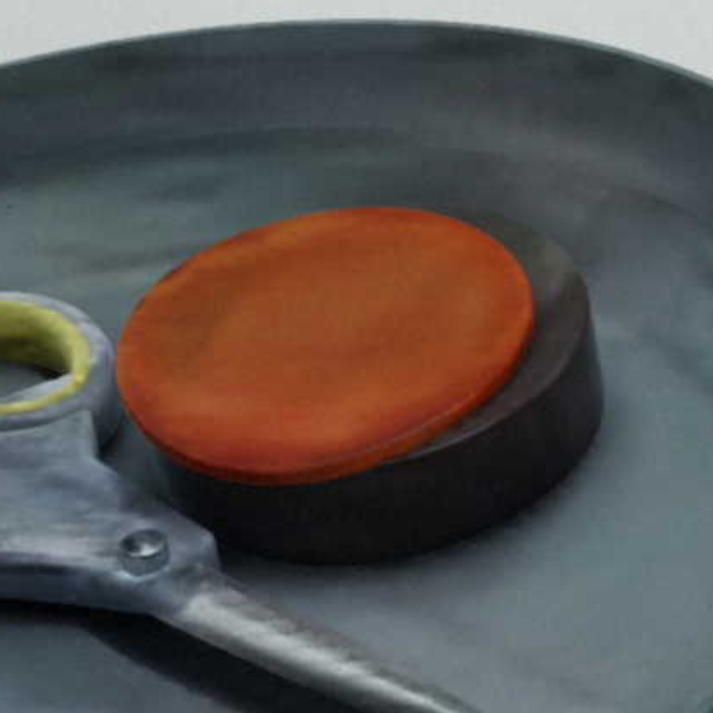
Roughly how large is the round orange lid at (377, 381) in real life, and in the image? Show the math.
True span ≈ 7.3 cm
Edge pixels: (137, 429), (595, 338)
Span in the image = √((595 − 137)² + (429 − 338)²) = 467 px
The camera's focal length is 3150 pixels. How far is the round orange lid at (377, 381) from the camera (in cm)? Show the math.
Distance = focal length × true span ÷ span in the image = 3150 × 7.3 ÷ 467 = 49.2 cm
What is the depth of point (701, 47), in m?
0.623
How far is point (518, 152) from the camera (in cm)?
55.8
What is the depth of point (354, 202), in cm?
56.6
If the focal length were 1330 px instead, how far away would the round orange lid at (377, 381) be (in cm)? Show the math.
Distance = focal length × true span ÷ span in the image = 1330 × 7.3 ÷ 467 = 20.8 cm
